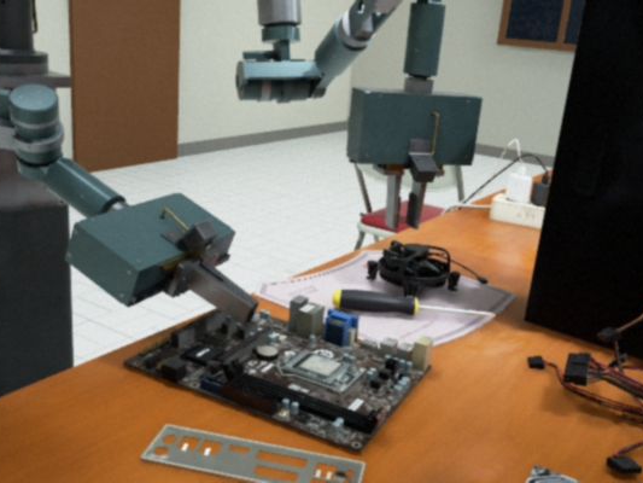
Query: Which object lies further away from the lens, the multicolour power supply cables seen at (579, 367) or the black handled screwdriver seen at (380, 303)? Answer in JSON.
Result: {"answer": "black handled screwdriver"}
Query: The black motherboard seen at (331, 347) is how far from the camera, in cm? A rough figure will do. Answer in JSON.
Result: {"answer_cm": 70}
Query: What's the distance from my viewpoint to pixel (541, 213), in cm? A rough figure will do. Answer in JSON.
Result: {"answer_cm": 120}
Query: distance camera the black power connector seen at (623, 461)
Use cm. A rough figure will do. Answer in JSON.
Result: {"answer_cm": 54}
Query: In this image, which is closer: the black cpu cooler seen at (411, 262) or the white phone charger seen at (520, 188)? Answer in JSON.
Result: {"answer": "black cpu cooler"}
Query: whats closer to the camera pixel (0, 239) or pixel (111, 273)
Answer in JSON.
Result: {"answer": "pixel (111, 273)"}
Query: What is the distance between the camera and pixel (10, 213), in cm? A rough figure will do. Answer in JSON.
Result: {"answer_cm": 89}
